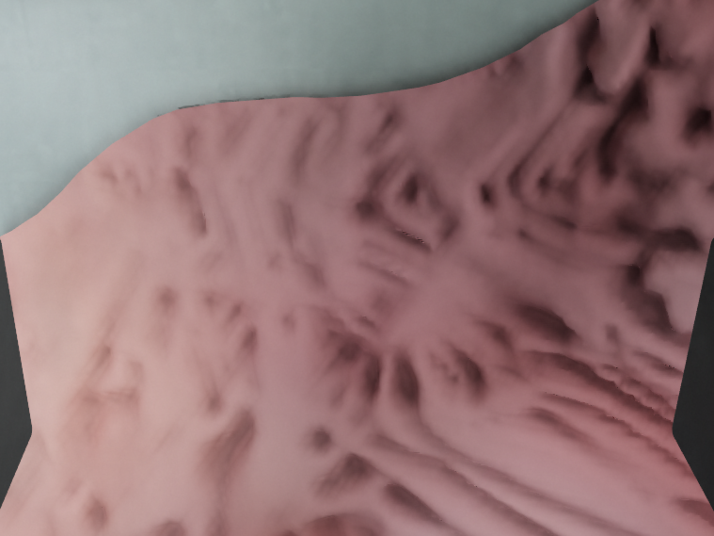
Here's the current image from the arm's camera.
### At what distance from the camera does the point at (182, 184) appear?
A) 472 mm B) 321 mm
B) 321 mm

### Tell me if the point at (362, 398) is beyond 200 mm from the camera.
A) No B) Yes
B) Yes

### I need the actual distance from the point at (182, 184) to the point at (659, 365), not the on-screen one.
A) 168 mm B) 286 mm C) 98 mm D) 58 mm
A) 168 mm

### Which has the larger distance to the camera, the point at (693, 191) or the point at (709, 272)?
A) the point at (693, 191) B) the point at (709, 272)
A) the point at (693, 191)

### Tell me the distance from the camera to the point at (347, 428).
A) 467 mm B) 326 mm
B) 326 mm

### I'd like the distance from the camera to the point at (177, 447).
A) 192 mm B) 330 mm
B) 330 mm

### Estimate the distance from the camera to the point at (659, 365).
A) 323 mm B) 90 mm C) 170 mm
A) 323 mm

